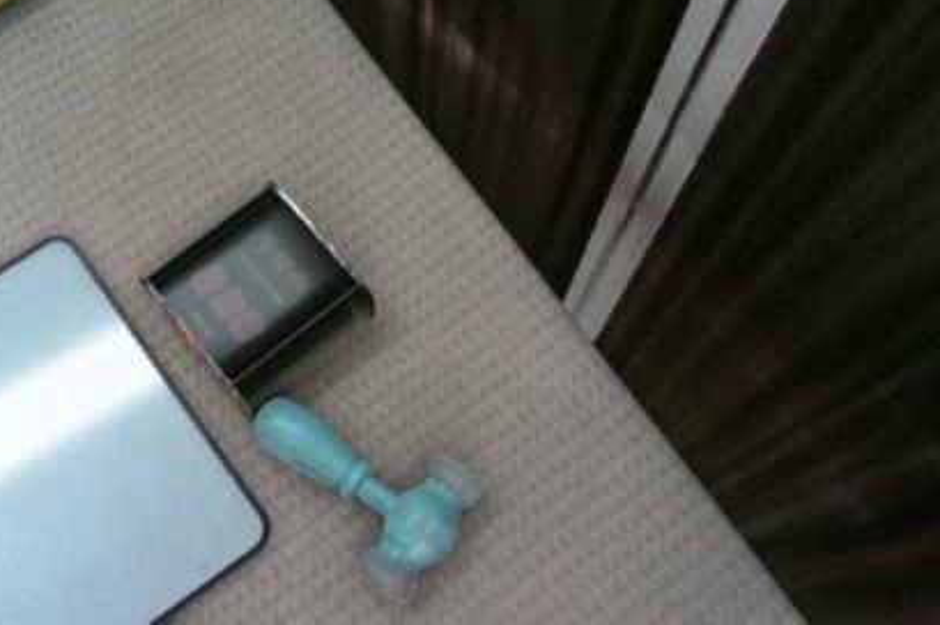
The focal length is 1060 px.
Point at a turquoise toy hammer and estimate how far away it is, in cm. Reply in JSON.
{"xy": [322, 458], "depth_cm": 56.0}
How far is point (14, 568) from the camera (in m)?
0.569
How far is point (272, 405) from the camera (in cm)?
57.2
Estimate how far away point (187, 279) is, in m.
0.577
